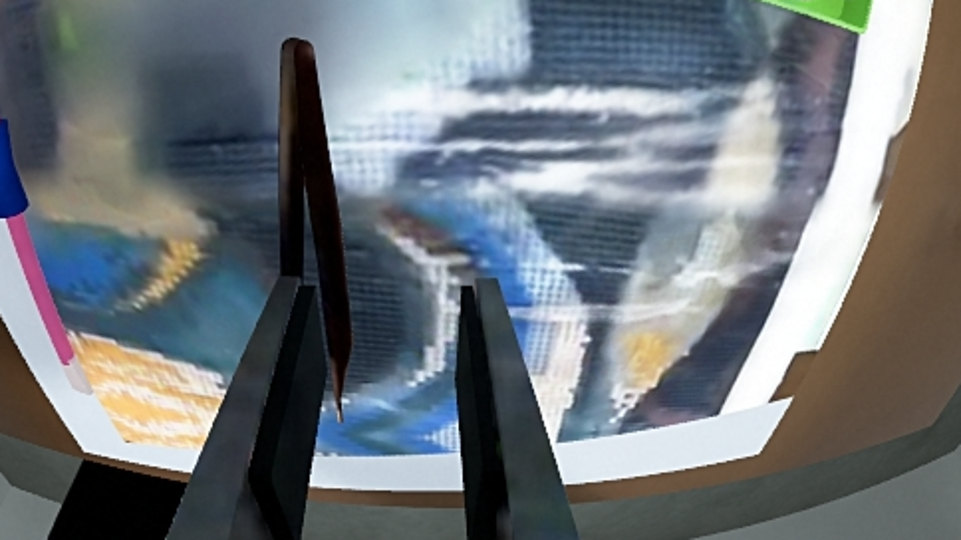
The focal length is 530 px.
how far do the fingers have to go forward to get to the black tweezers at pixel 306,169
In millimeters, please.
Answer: 34 millimeters.
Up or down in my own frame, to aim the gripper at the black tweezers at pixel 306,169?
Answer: Up.
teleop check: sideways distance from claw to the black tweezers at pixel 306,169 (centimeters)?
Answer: Left by 2.0 centimeters.
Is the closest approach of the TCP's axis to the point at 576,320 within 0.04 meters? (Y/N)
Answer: N.
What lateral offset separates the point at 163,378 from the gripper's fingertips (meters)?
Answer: Left by 0.083 meters.
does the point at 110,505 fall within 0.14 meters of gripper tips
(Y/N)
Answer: N.
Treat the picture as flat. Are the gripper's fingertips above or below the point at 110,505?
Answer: Above.
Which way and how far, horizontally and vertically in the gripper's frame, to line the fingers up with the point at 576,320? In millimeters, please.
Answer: Right by 53 millimeters, down by 33 millimeters.
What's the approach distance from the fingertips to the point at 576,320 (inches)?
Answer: 1.6 inches.
